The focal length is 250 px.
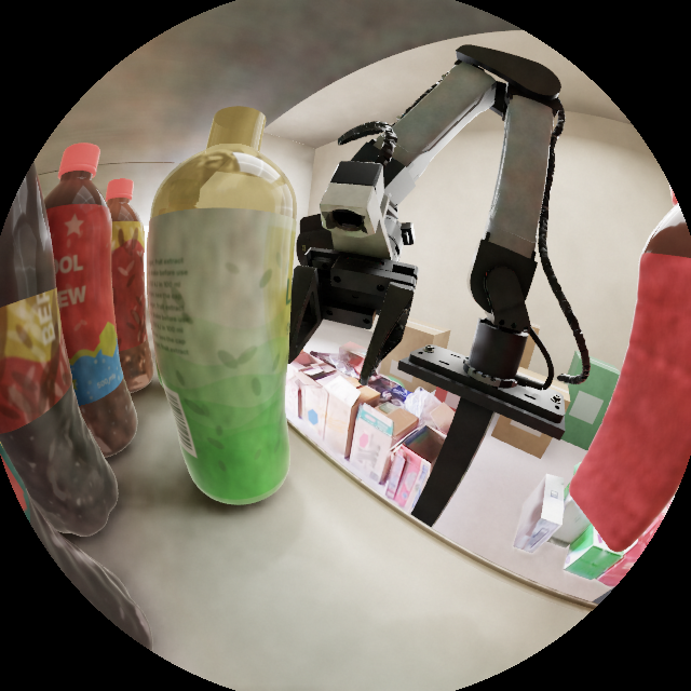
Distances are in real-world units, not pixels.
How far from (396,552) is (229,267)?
14.8cm

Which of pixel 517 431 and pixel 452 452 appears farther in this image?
pixel 517 431

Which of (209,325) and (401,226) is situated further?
(401,226)

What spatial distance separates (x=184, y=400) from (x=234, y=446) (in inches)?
1.18

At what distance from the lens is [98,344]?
98mm

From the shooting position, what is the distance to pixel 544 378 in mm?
1358

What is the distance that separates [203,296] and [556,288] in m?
0.242

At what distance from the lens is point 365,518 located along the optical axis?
11.7 cm

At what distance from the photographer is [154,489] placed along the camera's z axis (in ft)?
0.340

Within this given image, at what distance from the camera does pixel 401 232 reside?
26.0 centimetres

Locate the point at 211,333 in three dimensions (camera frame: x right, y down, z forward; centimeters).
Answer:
(-4.5, -0.4, 7.5)

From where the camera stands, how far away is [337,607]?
2.58 inches

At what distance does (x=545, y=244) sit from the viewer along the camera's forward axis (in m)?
0.171

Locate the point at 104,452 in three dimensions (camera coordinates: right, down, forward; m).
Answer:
(-0.166, 0.074, 0.102)

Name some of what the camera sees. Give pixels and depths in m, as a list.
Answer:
- tea bottle [228, 401]: 0.086 m

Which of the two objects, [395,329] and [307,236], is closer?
[395,329]

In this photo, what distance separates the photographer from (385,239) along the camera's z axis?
0.559 feet

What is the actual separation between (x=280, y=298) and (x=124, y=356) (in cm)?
20.1
